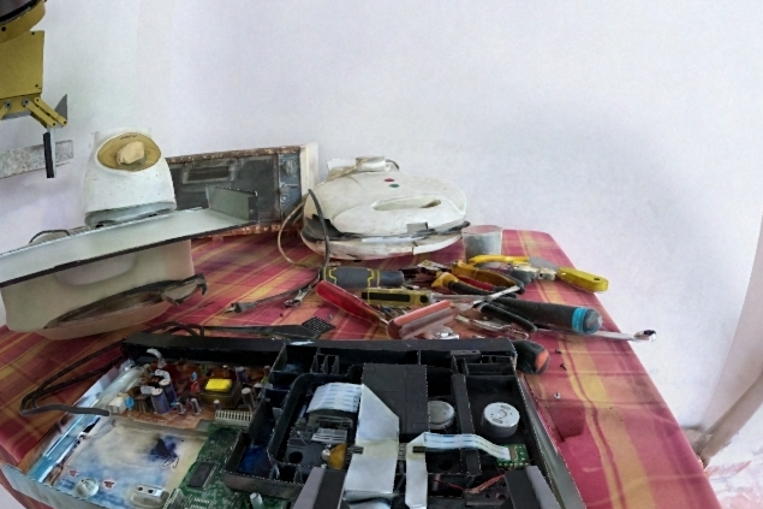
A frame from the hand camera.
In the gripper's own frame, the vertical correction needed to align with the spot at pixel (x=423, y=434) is 3 cm down.
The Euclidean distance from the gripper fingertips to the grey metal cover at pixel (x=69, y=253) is 44 cm.
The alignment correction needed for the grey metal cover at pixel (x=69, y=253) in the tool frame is 38 cm to the left and 7 cm up.
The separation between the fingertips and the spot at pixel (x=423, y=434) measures 9 cm.
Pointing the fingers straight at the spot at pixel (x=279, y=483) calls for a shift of 7 cm to the left and 4 cm down.
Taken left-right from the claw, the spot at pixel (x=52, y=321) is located 41 cm to the left.
